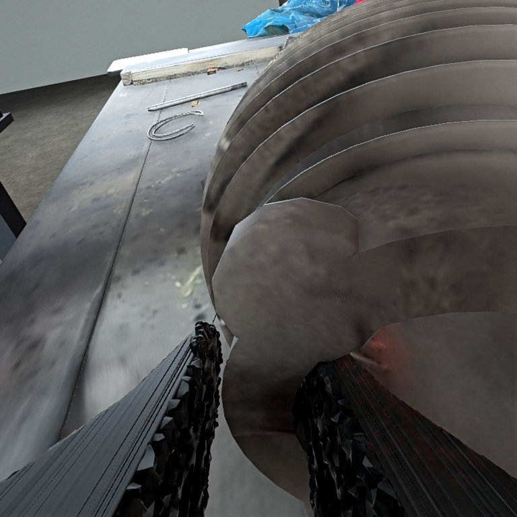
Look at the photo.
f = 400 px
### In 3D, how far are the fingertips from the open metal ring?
0.386 m.

